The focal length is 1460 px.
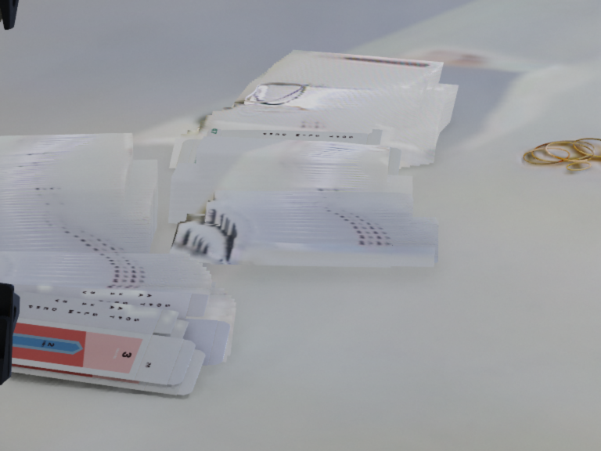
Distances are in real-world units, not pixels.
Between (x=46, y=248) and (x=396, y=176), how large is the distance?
13.63 inches

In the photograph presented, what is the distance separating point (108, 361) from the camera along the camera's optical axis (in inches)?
46.61

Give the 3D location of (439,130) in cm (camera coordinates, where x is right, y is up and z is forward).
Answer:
(15.7, 10.7, 165.0)

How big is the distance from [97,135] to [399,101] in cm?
34.6

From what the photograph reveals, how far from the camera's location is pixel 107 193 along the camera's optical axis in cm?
140.4

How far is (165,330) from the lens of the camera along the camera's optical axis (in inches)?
47.23

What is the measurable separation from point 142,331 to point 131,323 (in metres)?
0.013

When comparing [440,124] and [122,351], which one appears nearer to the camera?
[122,351]

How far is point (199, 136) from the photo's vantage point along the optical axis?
5.311 feet

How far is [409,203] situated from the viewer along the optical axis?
1382 millimetres

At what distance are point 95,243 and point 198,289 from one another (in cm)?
18.2

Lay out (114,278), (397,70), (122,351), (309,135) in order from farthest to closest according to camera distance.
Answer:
(397,70) → (309,135) → (114,278) → (122,351)

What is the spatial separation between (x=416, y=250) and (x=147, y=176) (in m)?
0.302

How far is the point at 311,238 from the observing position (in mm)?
1351

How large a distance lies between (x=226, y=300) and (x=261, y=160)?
228 millimetres

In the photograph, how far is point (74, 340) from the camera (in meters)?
1.203

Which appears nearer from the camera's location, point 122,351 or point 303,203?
point 122,351

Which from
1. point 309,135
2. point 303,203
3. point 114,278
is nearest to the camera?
point 114,278

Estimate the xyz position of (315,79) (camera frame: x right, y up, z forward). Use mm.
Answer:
(18, 169, 1700)

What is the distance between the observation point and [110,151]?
146.3cm

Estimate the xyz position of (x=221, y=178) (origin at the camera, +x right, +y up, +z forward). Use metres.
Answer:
(-0.079, 0.047, 1.448)

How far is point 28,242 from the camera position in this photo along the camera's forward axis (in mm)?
1397

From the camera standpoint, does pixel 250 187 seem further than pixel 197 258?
Yes
